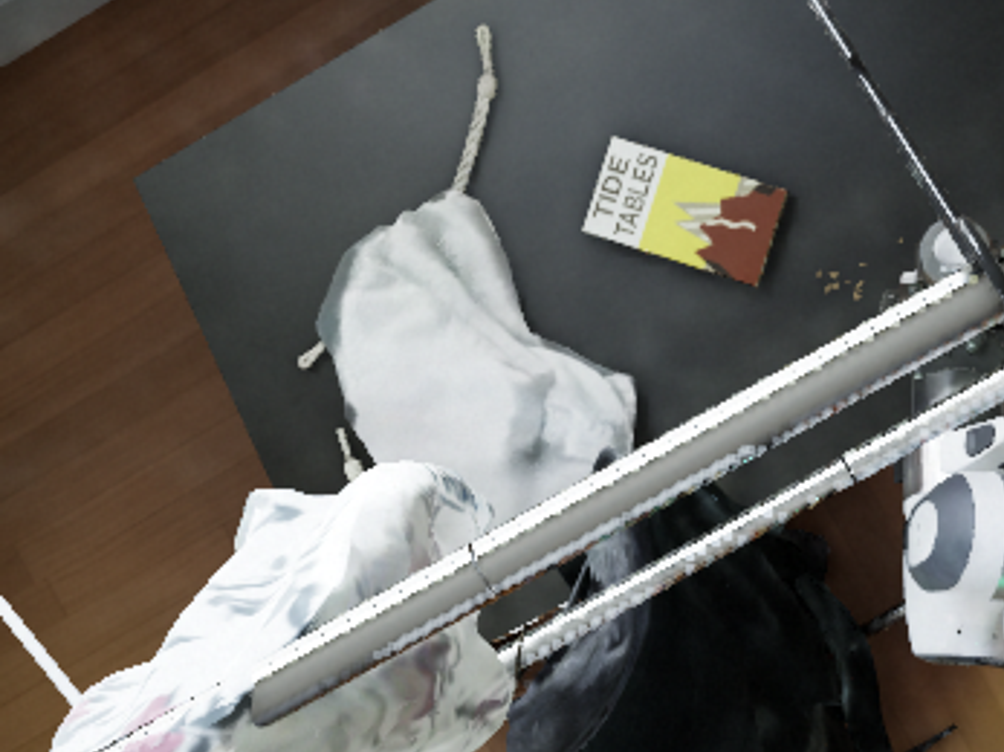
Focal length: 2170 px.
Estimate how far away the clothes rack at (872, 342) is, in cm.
79.7
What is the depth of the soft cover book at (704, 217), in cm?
200.5
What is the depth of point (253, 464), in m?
2.517
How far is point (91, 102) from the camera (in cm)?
255.2
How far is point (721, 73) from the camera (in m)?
1.996
